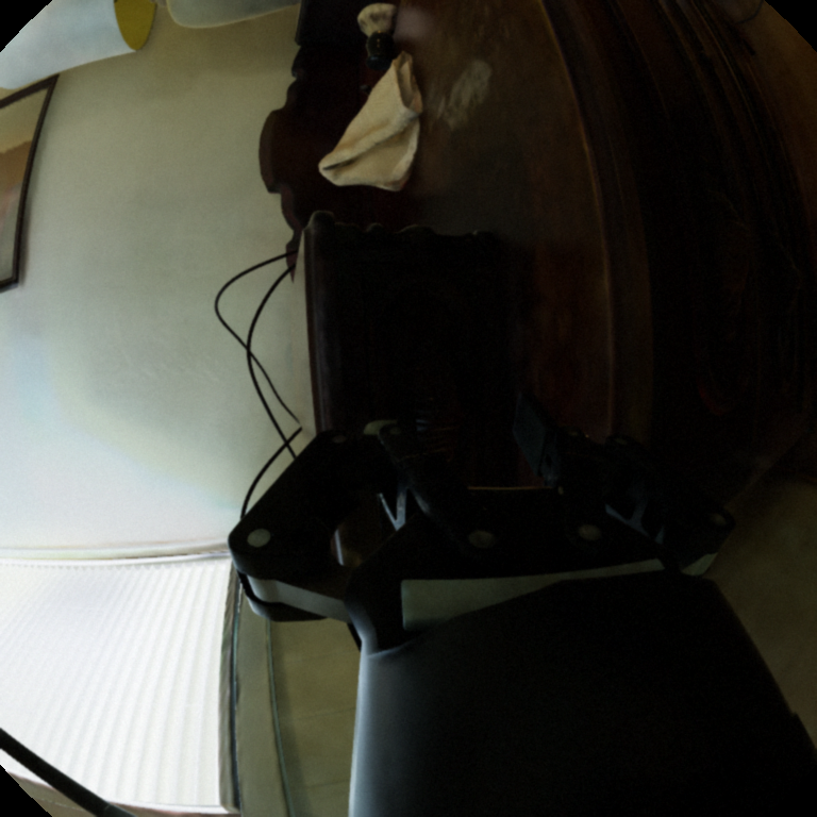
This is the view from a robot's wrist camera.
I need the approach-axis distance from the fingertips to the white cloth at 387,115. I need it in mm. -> The white cloth at 387,115: 241 millimetres.
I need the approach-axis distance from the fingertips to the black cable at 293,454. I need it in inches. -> 6.8 inches forward.
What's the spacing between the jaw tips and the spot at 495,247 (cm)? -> About 11.9 centimetres.
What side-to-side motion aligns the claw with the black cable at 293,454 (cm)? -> Looks like 14.7 centimetres left.
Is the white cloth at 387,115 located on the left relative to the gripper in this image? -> Yes
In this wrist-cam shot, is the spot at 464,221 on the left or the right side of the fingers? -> That's right.
